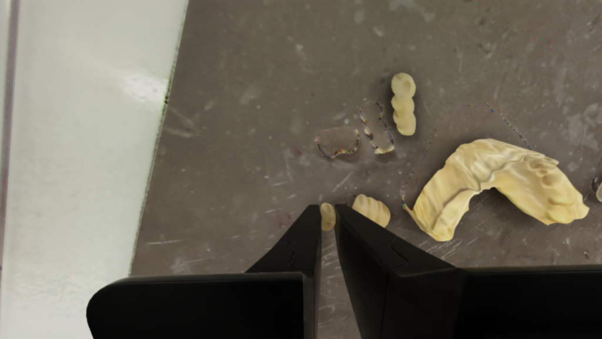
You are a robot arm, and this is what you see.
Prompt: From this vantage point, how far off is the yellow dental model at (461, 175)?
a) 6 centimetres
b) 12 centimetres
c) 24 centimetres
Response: b

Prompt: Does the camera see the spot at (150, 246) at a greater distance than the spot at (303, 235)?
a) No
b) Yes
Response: b

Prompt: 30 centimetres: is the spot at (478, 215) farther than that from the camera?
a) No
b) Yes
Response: a

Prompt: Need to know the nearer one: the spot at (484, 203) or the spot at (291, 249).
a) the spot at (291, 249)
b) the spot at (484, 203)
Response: a

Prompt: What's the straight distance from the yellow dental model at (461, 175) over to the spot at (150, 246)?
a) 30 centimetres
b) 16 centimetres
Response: b

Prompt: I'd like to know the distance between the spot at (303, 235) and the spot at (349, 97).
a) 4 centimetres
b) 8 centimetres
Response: b

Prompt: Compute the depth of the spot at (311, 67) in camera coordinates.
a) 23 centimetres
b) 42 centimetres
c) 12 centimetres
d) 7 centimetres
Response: c

